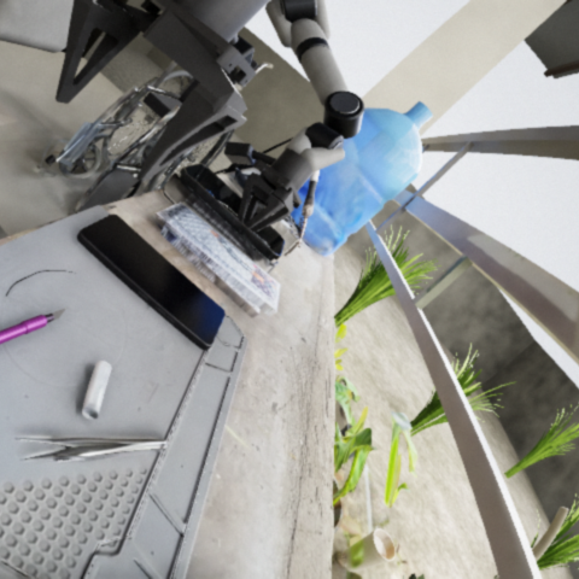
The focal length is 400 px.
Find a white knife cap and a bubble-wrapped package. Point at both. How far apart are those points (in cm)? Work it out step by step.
White knife cap: at (93, 397), depth ≈ 21.7 cm
Bubble-wrapped package: at (244, 302), depth ≈ 47.9 cm
Difference across the image ≈ 8.3 cm
Depth difference = 47.9 - 21.7 = 26.2 cm
Distance = √(difference across the image² + depth difference²) = √(8.3² + 26.2²) = 27.5 cm
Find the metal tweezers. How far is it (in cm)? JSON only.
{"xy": [91, 445], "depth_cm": 19.8}
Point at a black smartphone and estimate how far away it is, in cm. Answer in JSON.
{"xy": [177, 297], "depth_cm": 37.2}
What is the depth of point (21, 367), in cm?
19.8
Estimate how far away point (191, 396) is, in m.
0.30
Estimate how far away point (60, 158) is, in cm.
115.4
